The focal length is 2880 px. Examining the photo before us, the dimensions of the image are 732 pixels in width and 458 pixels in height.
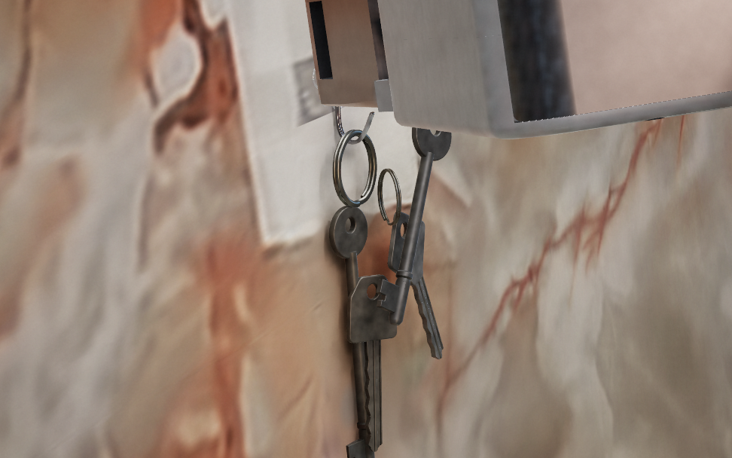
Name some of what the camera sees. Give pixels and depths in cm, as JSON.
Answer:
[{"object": "dark keys", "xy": [364, 340], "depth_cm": 101.1}]

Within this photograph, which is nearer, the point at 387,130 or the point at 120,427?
the point at 120,427

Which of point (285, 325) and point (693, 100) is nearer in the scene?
point (693, 100)

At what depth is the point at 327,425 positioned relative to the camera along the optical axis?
3.290 ft

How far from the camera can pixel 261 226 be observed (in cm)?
96.7

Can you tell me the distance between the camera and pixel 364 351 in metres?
1.01

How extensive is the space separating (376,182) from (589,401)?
18.9 centimetres

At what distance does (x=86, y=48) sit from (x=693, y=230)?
439 millimetres

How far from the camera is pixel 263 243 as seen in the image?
968 millimetres

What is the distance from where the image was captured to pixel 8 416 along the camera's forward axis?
2.802 ft

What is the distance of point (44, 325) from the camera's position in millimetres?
868

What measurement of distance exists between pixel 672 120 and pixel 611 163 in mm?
61

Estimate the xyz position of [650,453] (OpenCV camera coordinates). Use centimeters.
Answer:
(12.1, 9.5, 122.0)

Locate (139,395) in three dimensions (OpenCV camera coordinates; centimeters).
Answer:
(-7.1, 5.3, 90.9)

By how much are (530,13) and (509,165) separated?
0.58m

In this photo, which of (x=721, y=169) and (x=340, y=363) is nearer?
(x=340, y=363)

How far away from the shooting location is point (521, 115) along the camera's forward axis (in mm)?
537

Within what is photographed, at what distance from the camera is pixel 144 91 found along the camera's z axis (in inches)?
35.87
